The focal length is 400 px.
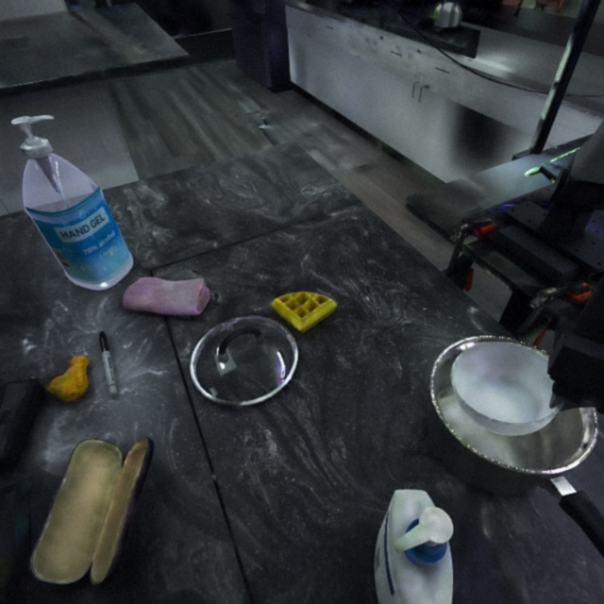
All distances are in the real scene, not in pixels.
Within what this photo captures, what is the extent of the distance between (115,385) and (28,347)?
0.199m

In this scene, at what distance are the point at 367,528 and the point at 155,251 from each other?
0.658 m

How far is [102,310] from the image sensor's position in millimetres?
726

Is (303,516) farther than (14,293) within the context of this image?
No

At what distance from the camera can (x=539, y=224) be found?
2.379ft

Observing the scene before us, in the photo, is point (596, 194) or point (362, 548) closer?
point (362, 548)

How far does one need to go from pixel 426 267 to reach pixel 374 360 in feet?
0.819

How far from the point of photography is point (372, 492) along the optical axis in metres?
0.486

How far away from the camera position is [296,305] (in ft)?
2.195

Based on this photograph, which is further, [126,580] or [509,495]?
[509,495]

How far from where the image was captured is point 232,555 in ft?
1.465

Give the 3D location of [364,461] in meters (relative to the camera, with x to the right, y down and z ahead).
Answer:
(0.081, 0.205, 0.513)

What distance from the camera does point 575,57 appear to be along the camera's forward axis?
861 mm

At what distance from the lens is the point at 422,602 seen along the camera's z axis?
29.4 centimetres

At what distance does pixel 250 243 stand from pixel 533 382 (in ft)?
1.908

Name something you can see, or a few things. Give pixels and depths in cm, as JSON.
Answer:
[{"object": "glasses case", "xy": [58, 555], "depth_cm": 43.8}, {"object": "pink cloth", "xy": [194, 295], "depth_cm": 69.6}, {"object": "clear glass lid", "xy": [231, 362], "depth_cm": 59.5}, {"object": "white bowl", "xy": [508, 379], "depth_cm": 49.3}, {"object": "yellow wedge", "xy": [300, 307], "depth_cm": 66.1}, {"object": "hand sanitizer bottle", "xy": [59, 221], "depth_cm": 64.0}]

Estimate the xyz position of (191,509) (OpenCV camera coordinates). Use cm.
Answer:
(-13.5, 25.2, 48.2)

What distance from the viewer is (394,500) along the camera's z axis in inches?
13.64
